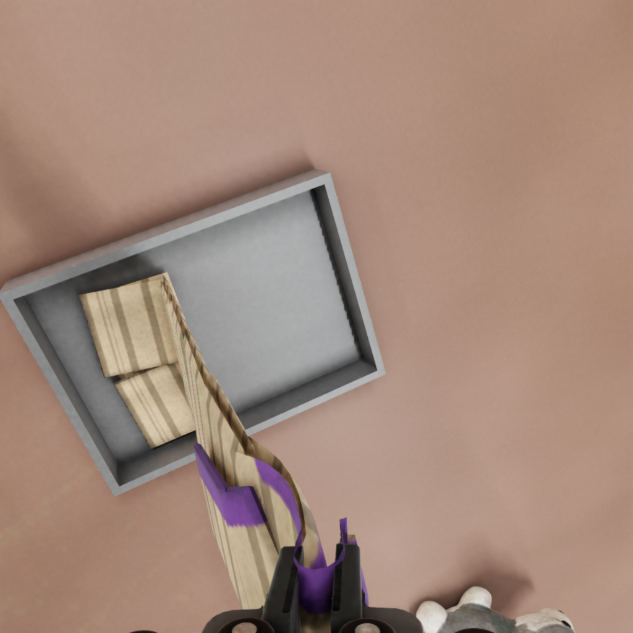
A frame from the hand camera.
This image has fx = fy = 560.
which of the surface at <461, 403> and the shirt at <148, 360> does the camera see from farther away The surface at <461, 403>
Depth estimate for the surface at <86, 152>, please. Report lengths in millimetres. 452 millimetres
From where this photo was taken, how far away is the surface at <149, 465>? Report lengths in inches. 20.8 inches
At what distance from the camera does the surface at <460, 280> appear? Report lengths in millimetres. 607 millimetres
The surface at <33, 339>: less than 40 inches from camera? Yes
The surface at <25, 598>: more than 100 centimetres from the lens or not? No
